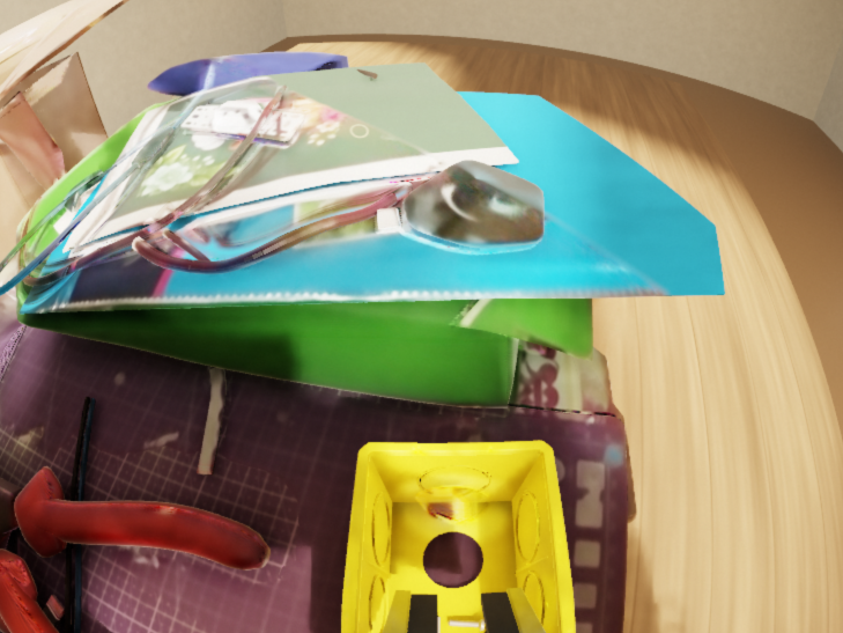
**Gripper needs to go left or right to reach the red handled pliers at (44, 512)? Tell me briefly.**
Looks like left.

**Need to align with the cables at (156, 145): what's my horizontal and vertical correction? Answer in a sentence.**
Shift it 18.4 centimeters to the left and 20.7 centimeters up.

**Am I, at my fingertips, closer than 70 centimeters to the spot at (6, 196)? (Y/N)**
Y

**How far is the spot at (105, 447) from my fingertips? Answer in a sentence.**
The fingertips are 19.1 centimeters from the spot at (105, 447).

